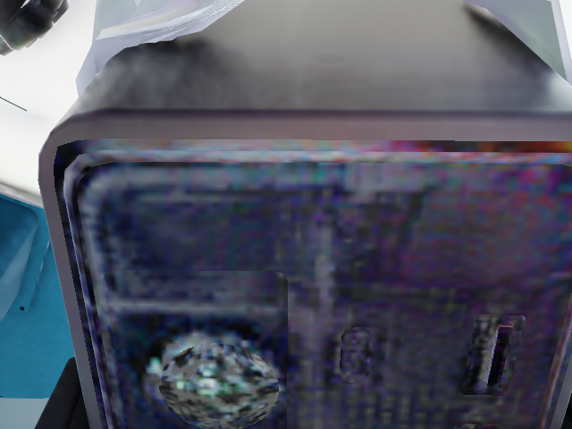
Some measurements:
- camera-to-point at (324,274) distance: 3.2 inches
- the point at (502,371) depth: 3.4 inches
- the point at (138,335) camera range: 3.3 inches
